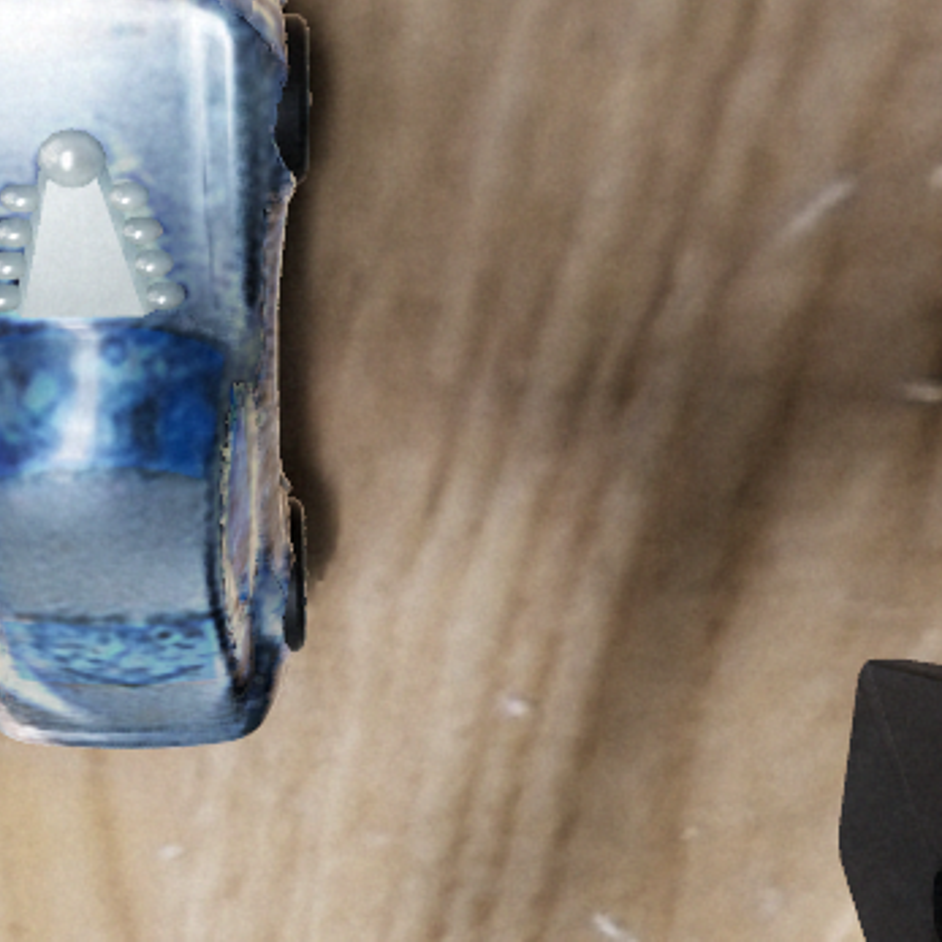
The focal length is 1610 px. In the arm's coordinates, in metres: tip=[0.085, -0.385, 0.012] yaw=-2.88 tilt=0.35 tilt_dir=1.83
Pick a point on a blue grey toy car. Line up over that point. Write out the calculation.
Blue grey toy car: pixel (153, 112)
Going straight down, the gripper lands at: (238, 465)
Error right in the image: about -0.005 m
Error up in the image: about 0.029 m
Image right, in the arm's axes = (cos(yaw), sin(yaw)) = (cos(-2.88), sin(-2.88)) = (-0.966, -0.259)
Image up, in the arm's axes = (-sin(yaw), cos(yaw)) = (0.259, -0.966)
Move = error right * image right + error up * image up = -0.005 * (-0.966, -0.259) + 0.029 * (0.259, -0.966) = (0.012, -0.027) m
Target = tip + move = (0.085, -0.385) + (0.012, -0.027) = (0.097, -0.412) m
Length of the move = sqrt(0.012^2 + (-0.027)^2) = 0.030 m
Lined up to begin with (within 0.02 m)? 0.030 >= 0.02, so no
